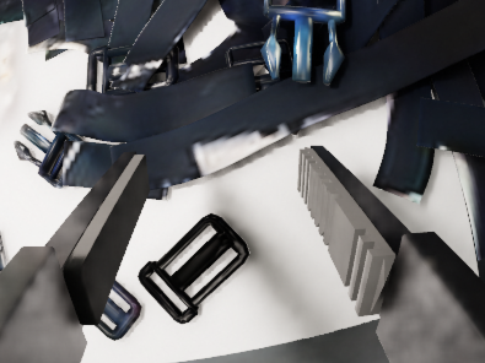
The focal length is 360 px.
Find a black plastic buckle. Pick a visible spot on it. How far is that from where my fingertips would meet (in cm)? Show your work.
Where the fingertips would meet: at (224, 169), depth ≈ 9.9 cm
Black plastic buckle: at (184, 272), depth ≈ 13.8 cm
Ahead = object depth - fingertip depth = 13.8 - 9.9 = 3.9 cm
Right of the fingertips ≈ -1.6 cm
Down from the fingertips ≈ 3.7 cm
Distance = √(ahead² + right² + down²) = √(3.9² + (-1.6)² + 3.7²) = 5.6 cm
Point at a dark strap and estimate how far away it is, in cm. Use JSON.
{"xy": [143, 123], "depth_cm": 14.1}
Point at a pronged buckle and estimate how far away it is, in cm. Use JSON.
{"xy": [330, 65], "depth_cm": 11.6}
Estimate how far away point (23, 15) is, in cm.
15.2
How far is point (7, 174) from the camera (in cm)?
15.7
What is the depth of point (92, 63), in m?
0.14
